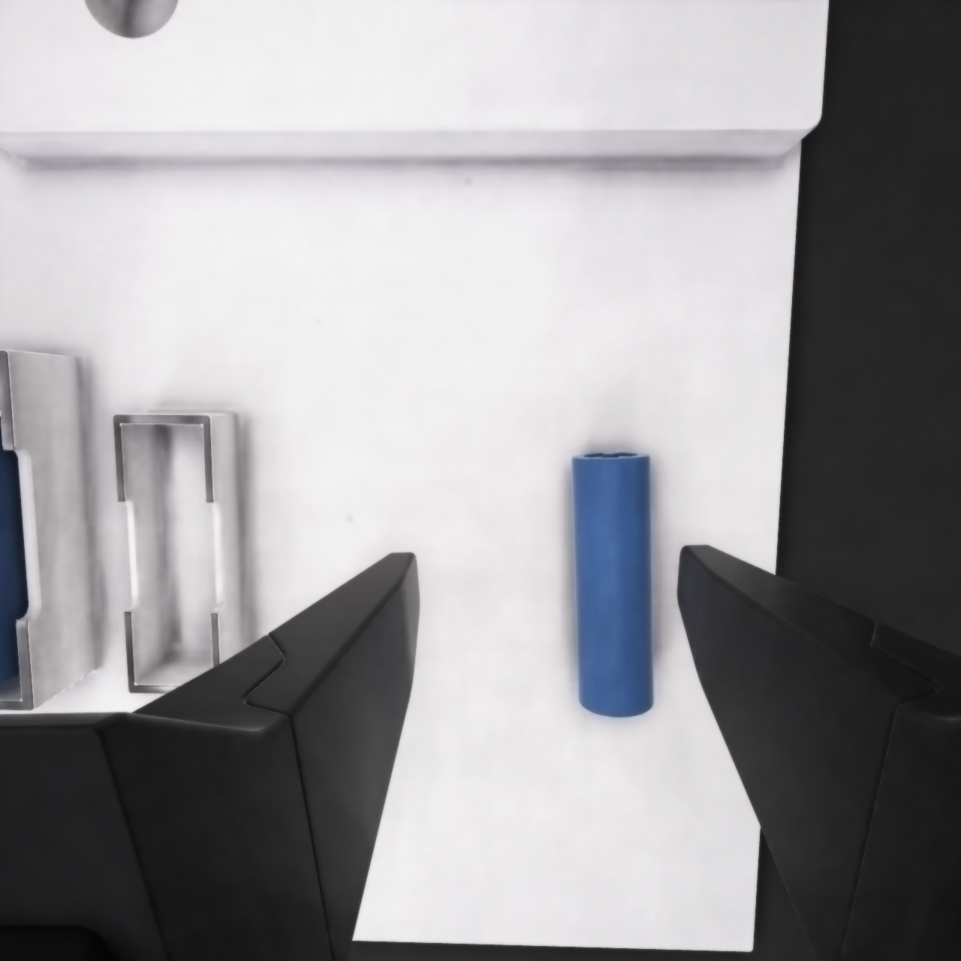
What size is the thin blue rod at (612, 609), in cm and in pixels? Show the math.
Physical span: about 5.0 cm
Edges: (610, 452), (614, 716)
Span in pixels = sqrt((614 - 610)^2 + (716 - 452)^2) = 264 px
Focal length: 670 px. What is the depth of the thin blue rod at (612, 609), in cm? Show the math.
Distance = focal length * physical span / span in pixels = 670 * 5.0 / 264 = 12.7 cm
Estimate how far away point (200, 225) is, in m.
0.13
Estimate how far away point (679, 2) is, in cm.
11.3
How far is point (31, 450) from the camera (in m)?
0.12
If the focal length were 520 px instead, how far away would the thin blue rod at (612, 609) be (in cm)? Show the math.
Distance = focal length * physical span / span in pixels = 520 * 5.0 / 264 = 9.8 cm
